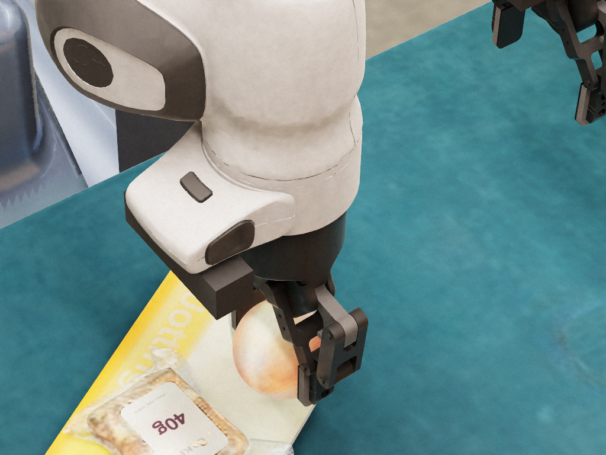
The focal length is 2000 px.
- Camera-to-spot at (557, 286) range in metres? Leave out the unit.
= 1.50
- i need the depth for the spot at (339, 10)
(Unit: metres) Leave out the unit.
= 1.00
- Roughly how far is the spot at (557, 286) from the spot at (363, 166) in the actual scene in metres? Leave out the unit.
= 0.19
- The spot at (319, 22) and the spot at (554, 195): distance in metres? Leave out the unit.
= 0.60
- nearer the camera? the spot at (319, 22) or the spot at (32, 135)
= spot at (319, 22)
